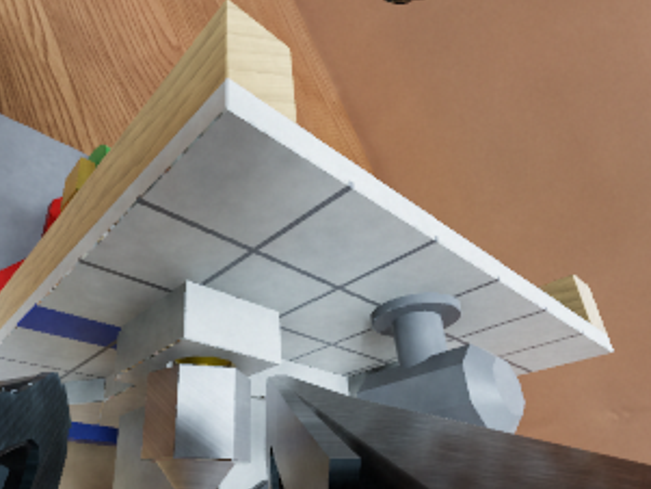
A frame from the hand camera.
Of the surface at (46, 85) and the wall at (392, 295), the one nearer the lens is the wall at (392, 295).
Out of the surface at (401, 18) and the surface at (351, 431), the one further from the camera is the surface at (401, 18).
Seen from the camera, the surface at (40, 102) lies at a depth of 292mm.
